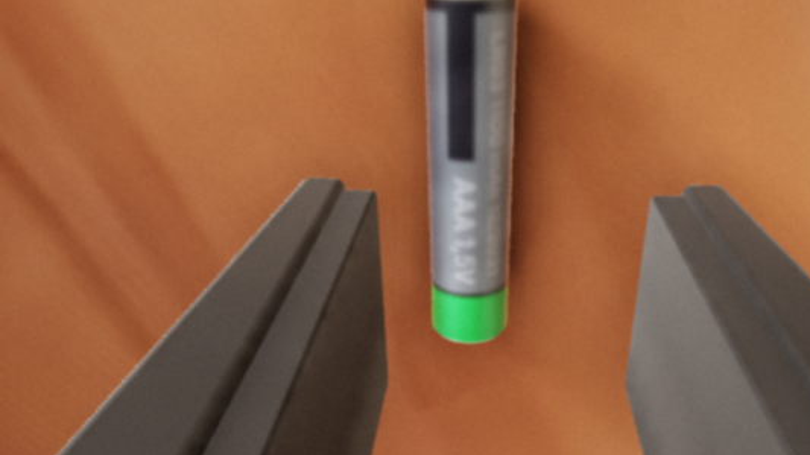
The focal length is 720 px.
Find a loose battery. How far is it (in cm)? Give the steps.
Pixel: (465, 105)
Endpoints: (428, 163), (512, 163)
Apparent size = 512 − 428 = 84 px
True size ≈ 1.0 cm
Depth = focal length × true size ÷ apparent size = 720 × 1.0 ÷ 84 = 8.6 cm
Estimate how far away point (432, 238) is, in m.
0.092
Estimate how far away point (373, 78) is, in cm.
8.9
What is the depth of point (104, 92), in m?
0.090
